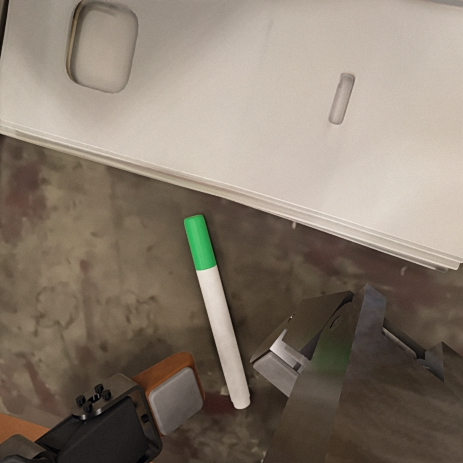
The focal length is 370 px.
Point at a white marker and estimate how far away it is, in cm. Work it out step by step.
Location: (219, 312)
Edges: (206, 269), (242, 408)
Apparent span = sqrt((242 - 206)^2 + (408 - 269)^2) = 144 px
Actual span: about 9.2 cm
Distance from the camera = focal length * actual span / apparent span = 370 * 9.2 / 144 = 23.6 cm
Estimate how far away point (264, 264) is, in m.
0.227
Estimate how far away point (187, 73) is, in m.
0.184
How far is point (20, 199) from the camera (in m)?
0.233
